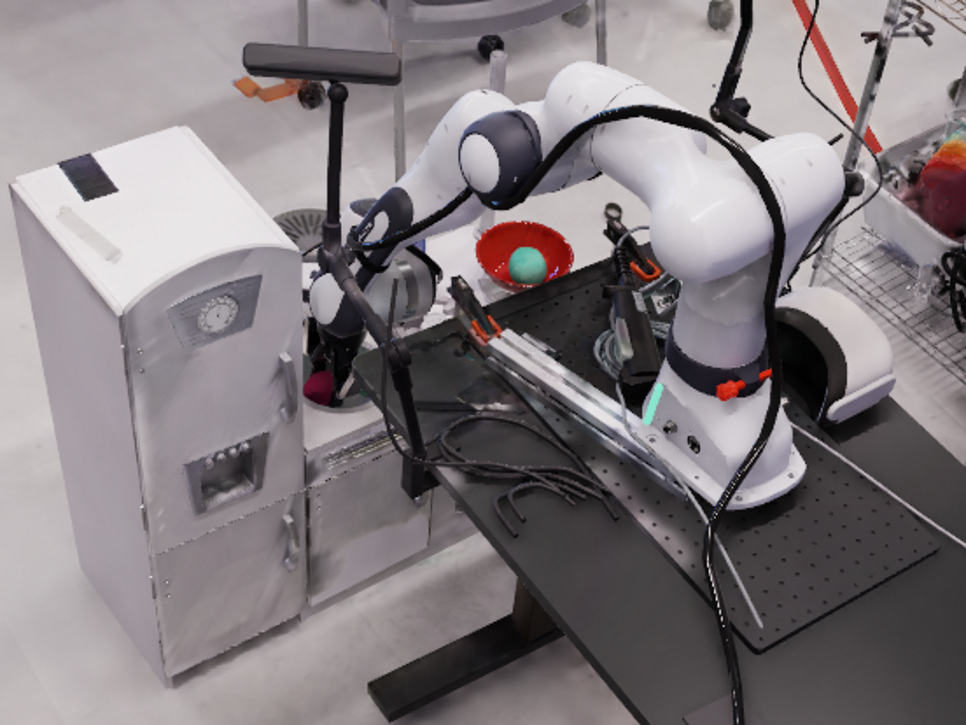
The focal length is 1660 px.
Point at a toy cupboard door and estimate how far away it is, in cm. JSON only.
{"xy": [384, 522], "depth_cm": 269.8}
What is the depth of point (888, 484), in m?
2.109
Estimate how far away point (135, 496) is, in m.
2.303
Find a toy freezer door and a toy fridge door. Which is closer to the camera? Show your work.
Toy freezer door: at (226, 563), depth ≈ 249.5 cm
Toy fridge door: at (228, 349), depth ≈ 217.1 cm
Comparison: 217.1 < 249.5
Answer: toy fridge door
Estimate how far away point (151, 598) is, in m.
2.471
